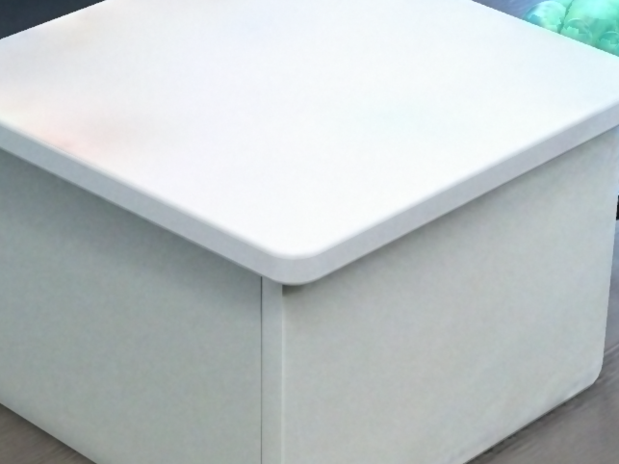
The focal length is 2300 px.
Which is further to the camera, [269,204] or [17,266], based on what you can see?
[17,266]

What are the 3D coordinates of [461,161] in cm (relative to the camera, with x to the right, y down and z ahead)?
(4.0, -1.9, 60.6)

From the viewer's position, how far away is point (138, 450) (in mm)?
647

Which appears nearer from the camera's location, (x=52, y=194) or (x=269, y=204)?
(x=269, y=204)

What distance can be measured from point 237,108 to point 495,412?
11.9cm

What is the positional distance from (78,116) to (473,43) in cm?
12.1

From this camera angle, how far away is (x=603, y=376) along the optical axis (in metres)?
0.71

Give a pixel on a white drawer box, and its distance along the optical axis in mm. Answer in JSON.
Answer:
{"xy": [380, 159], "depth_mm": 606}

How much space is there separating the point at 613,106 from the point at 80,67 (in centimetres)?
15.1

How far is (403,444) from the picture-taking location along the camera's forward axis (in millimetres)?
638

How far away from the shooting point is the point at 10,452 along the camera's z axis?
2.199ft

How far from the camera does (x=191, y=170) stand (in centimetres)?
59.9

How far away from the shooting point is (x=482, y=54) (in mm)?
664

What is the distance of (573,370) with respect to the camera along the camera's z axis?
2.266ft

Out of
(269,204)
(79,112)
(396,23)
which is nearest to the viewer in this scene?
(269,204)

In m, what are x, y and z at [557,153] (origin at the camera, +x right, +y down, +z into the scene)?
(0.068, -0.021, 0.627)

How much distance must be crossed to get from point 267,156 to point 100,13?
0.10m

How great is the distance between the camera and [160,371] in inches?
24.61
